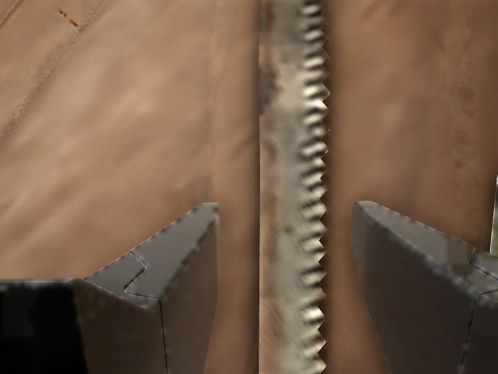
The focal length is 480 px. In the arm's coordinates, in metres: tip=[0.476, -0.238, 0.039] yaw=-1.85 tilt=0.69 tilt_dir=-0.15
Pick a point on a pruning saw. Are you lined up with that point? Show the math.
Pruning saw: pixel (285, 36)
Spot straight below the gripper: (287, 232)
Error right in the picture ≈ 0.003 m
Error up in the picture ≈ 0.056 m
Picture right, in the arm's axes = (cos(yaw), sin(yaw)) = (cos(-1.85), sin(-1.85)) = (-0.276, -0.961)
Picture up, in the arm's axes = (-sin(yaw), cos(yaw)) = (0.961, -0.276)
Move = error right · picture right + error up · picture up = 0.003 · (-0.276, -0.961) + 0.056 · (0.961, -0.276) = (0.053, -0.018) m
Target = tip + move = (0.476, -0.238) + (0.053, -0.018) = (0.529, -0.256) m
Distance to move = √(0.053² + (-0.018)²) = 0.056 m
Lined up (within 0.02 m)? 0.056 ≥ 0.02, so no
